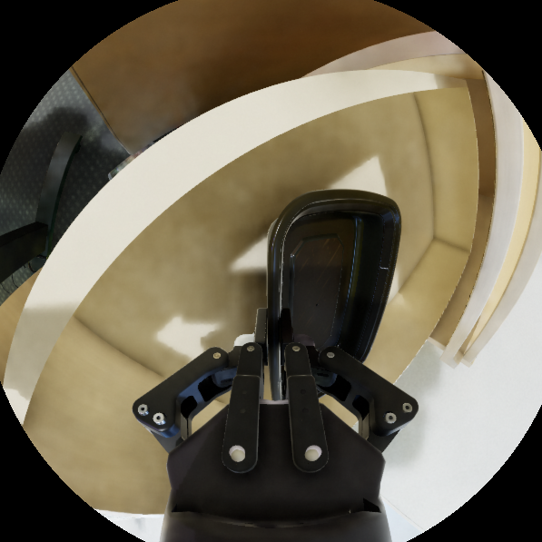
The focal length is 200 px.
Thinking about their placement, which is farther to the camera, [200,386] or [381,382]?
[200,386]

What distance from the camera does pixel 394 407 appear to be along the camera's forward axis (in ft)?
0.198

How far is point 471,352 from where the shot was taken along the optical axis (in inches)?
6.63

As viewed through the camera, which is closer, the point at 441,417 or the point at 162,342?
the point at 162,342

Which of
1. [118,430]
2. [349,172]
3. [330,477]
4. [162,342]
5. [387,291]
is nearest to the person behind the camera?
[330,477]

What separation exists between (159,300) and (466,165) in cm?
43.6

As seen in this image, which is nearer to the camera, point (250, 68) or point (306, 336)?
point (306, 336)

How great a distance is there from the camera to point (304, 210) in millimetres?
109

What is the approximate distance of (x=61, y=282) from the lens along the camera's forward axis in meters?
0.024

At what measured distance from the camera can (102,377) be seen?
0.277 feet

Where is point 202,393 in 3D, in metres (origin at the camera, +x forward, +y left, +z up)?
(0.095, 0.039, -0.068)

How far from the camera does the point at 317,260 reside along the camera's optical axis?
0.177 m

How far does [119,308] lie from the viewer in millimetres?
112

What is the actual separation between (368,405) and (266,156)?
0.166 m

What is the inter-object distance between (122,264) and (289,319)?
115mm

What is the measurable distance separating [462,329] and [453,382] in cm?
21.6

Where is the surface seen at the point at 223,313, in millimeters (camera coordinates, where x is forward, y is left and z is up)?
(156, 38, -34)

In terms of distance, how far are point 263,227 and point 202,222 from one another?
0.046 m

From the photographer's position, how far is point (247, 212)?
13.7 centimetres

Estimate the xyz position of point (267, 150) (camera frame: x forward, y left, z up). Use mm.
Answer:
(125, 3, 85)

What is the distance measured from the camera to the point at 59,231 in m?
0.385

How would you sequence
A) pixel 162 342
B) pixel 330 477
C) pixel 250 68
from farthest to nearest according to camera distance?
pixel 250 68, pixel 162 342, pixel 330 477

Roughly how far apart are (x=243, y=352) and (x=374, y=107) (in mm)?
262
